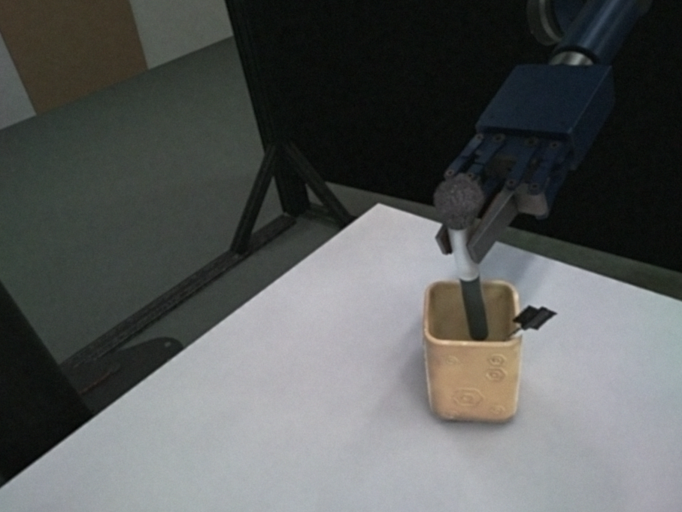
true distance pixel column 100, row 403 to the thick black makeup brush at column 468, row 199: 894 mm
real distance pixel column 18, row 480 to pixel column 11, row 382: 253 mm
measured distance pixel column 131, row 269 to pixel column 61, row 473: 1609 mm
